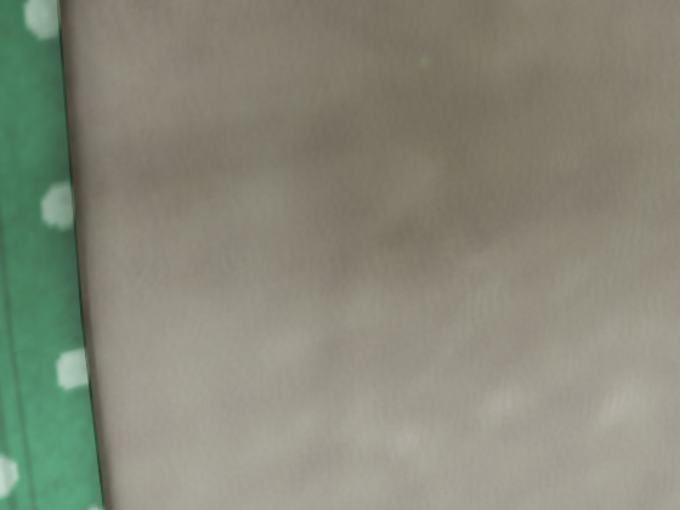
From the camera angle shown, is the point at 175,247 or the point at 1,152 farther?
the point at 175,247

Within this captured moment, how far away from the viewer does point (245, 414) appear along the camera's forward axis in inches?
11.96

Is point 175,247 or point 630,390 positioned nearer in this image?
point 175,247

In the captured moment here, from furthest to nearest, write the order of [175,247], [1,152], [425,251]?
[425,251]
[175,247]
[1,152]

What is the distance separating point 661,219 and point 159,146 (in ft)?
0.436

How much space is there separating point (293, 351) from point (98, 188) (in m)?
0.061

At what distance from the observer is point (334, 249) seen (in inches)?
11.73

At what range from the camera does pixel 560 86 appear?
0.311 m

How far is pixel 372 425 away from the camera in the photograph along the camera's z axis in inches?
12.71

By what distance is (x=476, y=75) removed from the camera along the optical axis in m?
0.298

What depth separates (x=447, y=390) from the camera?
0.330 meters

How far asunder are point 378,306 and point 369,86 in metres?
0.051

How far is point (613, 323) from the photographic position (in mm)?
348

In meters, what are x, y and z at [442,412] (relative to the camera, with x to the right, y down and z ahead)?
(0.023, 0.036, 0.332)

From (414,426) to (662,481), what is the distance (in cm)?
8.7

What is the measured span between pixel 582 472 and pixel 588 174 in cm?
8.3

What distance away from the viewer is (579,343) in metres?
0.345

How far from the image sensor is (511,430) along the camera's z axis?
34.6cm

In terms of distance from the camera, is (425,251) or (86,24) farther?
(425,251)

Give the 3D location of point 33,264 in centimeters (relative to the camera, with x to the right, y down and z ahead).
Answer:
(-5.6, 0.2, 25.9)

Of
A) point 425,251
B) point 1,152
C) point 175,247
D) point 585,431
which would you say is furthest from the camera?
point 585,431

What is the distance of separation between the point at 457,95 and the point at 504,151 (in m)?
0.020

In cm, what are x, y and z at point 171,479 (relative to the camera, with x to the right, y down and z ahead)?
(-3.5, 4.7, 30.1)
